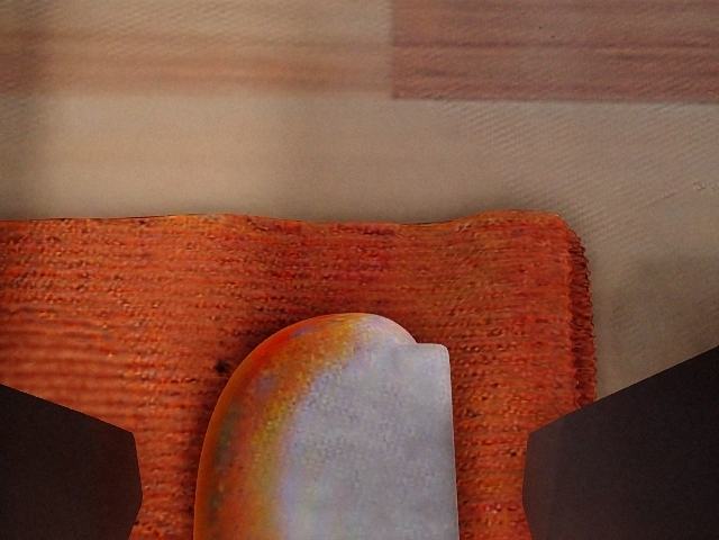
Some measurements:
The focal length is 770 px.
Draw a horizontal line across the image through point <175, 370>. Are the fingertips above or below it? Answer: Below
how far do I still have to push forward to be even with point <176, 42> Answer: 2.8 inches
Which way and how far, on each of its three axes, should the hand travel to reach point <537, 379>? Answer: Right 1.3 inches / up 0.1 inches / forward 0.8 inches
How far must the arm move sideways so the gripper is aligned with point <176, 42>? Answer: Left 1.3 inches
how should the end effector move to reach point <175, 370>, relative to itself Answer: Left 1.1 inches / up 0.0 inches / forward 0.9 inches
